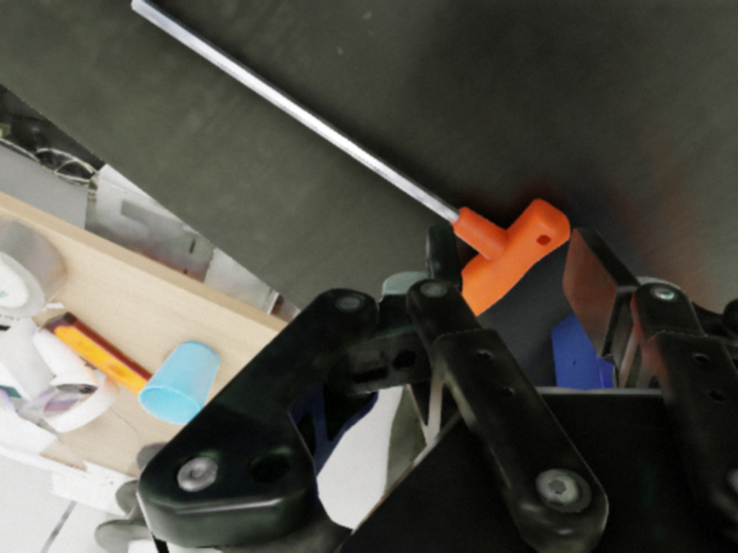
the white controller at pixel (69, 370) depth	73.9 cm
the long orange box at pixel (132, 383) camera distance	78.4 cm
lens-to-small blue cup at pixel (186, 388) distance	66.0 cm
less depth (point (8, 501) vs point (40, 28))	point (40, 28)
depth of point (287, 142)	21.4 cm
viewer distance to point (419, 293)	11.5 cm
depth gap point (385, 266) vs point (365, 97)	5.2 cm
